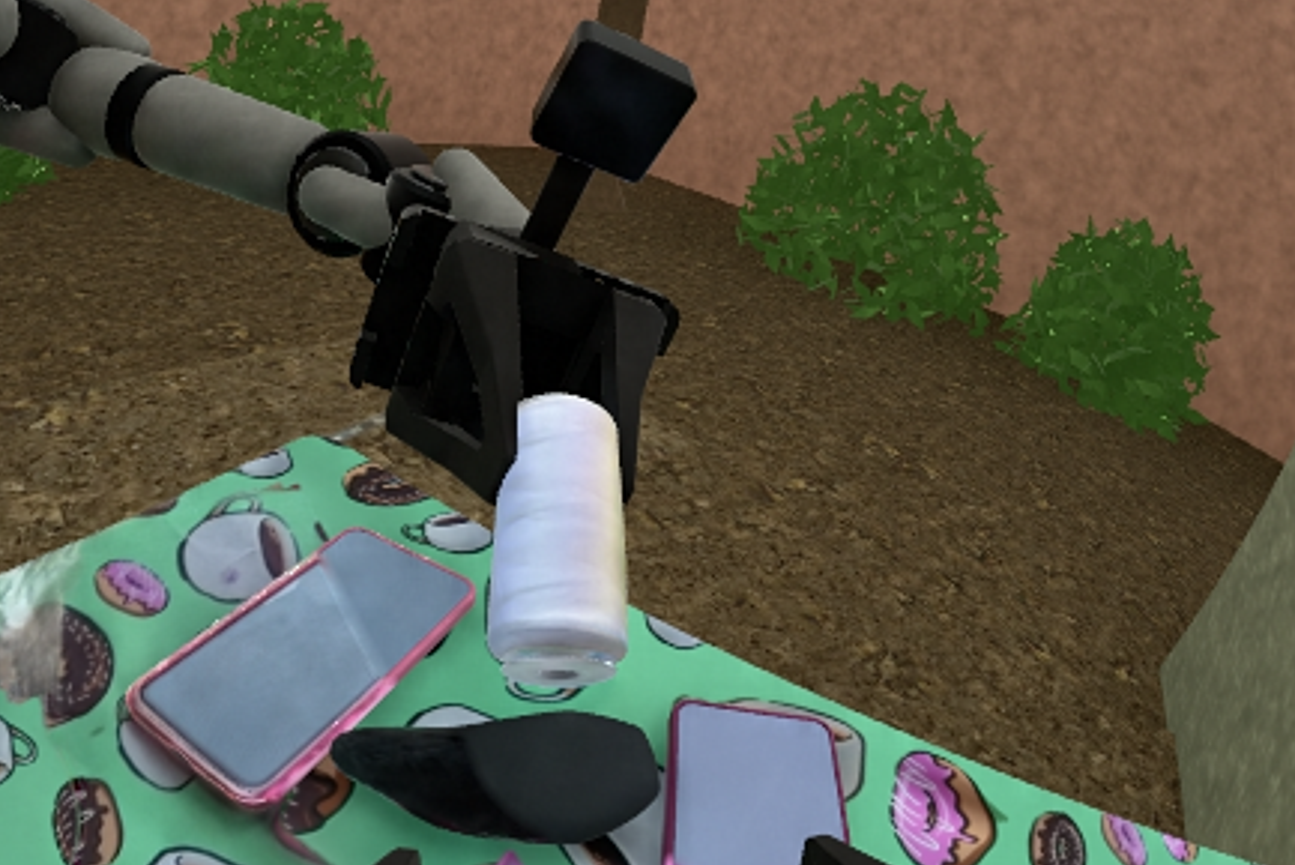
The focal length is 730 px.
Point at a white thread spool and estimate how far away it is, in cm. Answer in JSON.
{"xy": [548, 513], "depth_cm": 14.7}
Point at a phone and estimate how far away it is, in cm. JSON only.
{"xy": [240, 707], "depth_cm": 25.7}
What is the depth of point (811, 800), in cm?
25.9
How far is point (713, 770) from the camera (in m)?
0.271
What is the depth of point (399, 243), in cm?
22.3
